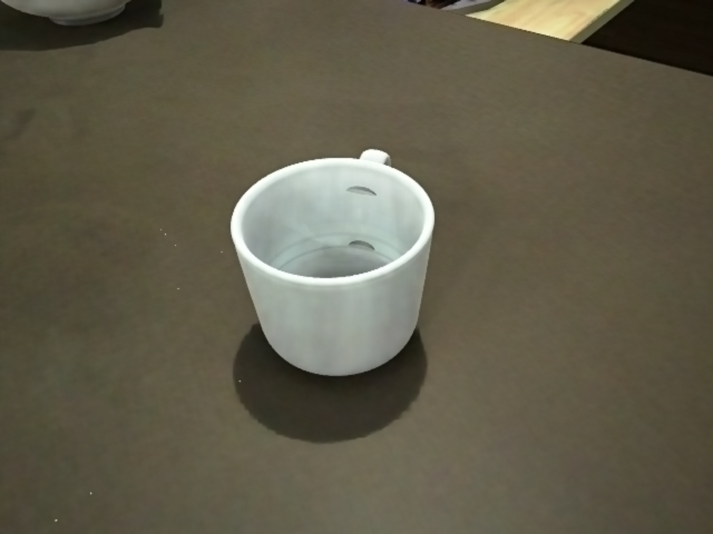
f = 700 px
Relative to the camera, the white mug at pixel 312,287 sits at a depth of 281 mm.
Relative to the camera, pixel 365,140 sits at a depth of 495 mm.
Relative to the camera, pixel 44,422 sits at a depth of 324 mm.
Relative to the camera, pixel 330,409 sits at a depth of 323 mm.
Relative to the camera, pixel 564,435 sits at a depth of 309 mm.
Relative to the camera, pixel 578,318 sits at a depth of 360 mm.
